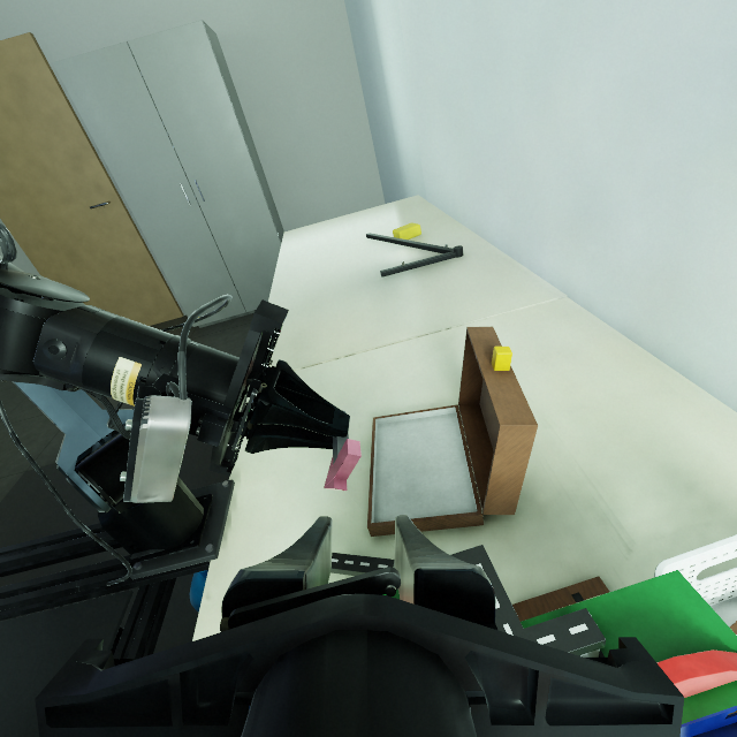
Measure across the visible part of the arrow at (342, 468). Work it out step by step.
True size ≈ 3.8 cm
Endpoints: (339, 490), (348, 437)
Size in pixels = √((348 − 339)² + (490 − 437)²) = 54 px
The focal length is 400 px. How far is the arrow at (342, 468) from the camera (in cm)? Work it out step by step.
Distance = focal length × true size ÷ size in pixels = 400 × 3.8 ÷ 54 = 28.1 cm
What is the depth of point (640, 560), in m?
0.400
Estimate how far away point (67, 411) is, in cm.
43.8
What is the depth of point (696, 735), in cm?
22.3
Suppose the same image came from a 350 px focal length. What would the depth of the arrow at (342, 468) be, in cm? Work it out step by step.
Distance = focal length × true size ÷ size in pixels = 350 × 3.8 ÷ 54 = 24.6 cm
